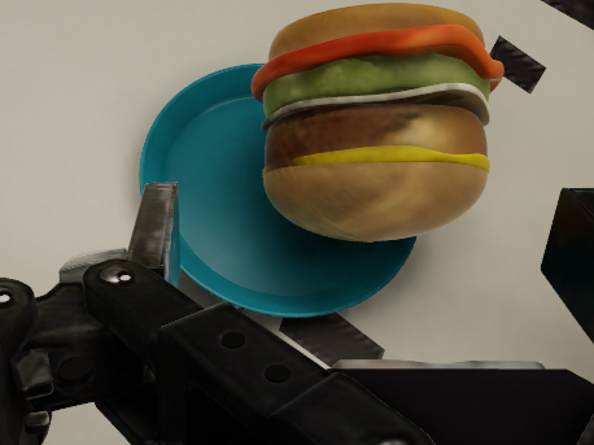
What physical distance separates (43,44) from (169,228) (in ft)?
0.54

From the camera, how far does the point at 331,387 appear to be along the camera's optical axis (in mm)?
83

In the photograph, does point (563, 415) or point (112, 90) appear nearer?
point (563, 415)

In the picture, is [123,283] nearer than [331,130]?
Yes

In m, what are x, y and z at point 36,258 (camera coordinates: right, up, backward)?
(-0.085, -0.012, -0.227)

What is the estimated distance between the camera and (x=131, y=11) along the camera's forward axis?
0.925 feet

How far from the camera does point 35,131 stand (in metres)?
0.25

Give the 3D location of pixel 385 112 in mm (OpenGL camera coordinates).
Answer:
(24, 29, -200)

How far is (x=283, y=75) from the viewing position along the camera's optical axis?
213 millimetres

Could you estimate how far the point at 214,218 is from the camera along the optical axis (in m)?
0.25

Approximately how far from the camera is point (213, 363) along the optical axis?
0.09 meters

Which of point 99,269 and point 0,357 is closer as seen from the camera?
point 0,357

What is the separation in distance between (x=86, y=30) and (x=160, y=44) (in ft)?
0.09

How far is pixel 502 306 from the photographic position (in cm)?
25.9

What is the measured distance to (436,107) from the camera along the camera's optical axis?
0.20 metres

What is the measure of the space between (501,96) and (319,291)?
0.394ft

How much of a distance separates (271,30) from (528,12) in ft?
0.38
